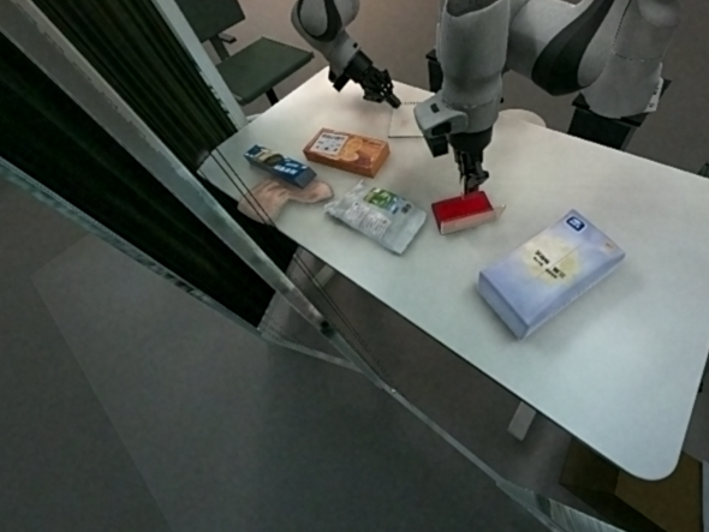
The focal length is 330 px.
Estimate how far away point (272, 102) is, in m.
1.975
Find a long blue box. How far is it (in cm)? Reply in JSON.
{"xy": [257, 154], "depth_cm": 88.7}
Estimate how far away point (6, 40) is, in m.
0.555
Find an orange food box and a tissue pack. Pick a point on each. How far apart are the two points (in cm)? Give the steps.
Orange food box: pixel (325, 145), depth: about 86.8 cm
Tissue pack: pixel (550, 261), depth: about 55.1 cm
Offset in the image plane: about 51.8 cm
Depth offset = 86.8 - 55.1 = 31.7 cm
Total distance = sqrt(offset in the image plane^2 + depth offset^2) = sqrt(51.8^2 + 31.7^2) = 60.7 cm
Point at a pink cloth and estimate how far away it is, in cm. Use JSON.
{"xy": [272, 201], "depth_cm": 79.9}
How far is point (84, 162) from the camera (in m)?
0.682
